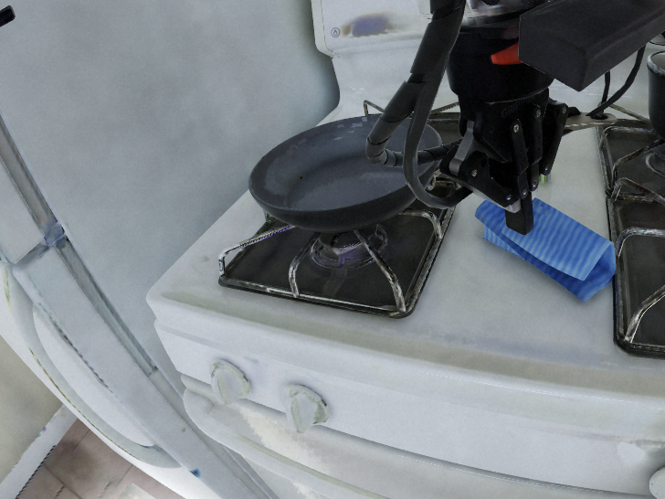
Operator: Determine whether the spot at pixel (23,276) or the spot at pixel (564,334) is closer to the camera.
[1] the spot at pixel (23,276)
[2] the spot at pixel (564,334)
Robot: 2
Operator: Need depth of the burner grate seen at (385,269) from the camera.
[1] 58.2 cm
[2] 36.3 cm
Robot: 2
Operator: Could you estimate how far the spot at pixel (659,131) is from the camera?
[1] 65.2 cm
[2] 41.1 cm
Robot: 2
Operator: what is distance of the spot at pixel (331,41) to the camera
[1] 112.6 cm
[2] 71.2 cm
Robot: 2
Operator: Let me know the depth of the spot at pixel (467,460).
[1] 33.3 cm
[2] 72.0 cm
Robot: 1
Operator: please estimate depth for the spot at pixel (13,175)
[1] 73.5 cm
[2] 33.9 cm
Robot: 2
